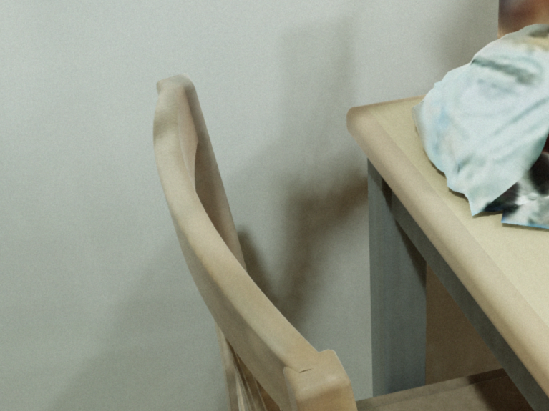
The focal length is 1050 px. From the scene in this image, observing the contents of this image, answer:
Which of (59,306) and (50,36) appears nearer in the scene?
(50,36)

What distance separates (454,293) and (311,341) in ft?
1.413

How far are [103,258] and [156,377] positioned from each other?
0.196 meters

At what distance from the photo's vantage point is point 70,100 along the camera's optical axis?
45.28 inches

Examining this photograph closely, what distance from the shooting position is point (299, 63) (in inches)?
46.99

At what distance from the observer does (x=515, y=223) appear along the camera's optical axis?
2.934 feet

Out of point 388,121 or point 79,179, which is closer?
point 388,121

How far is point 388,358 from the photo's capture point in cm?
123.2

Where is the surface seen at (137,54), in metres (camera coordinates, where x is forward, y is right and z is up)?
(1.143, -0.149, 0.164)

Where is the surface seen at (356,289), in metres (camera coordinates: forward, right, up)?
(1.366, 0.107, -0.109)

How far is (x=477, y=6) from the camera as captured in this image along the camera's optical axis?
1.212m

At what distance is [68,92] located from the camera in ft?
3.758

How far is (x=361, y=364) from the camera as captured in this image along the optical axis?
142.9 cm

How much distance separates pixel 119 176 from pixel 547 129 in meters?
0.514

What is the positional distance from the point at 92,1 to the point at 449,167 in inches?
16.49

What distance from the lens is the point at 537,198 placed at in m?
0.932

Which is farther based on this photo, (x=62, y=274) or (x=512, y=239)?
(x=62, y=274)
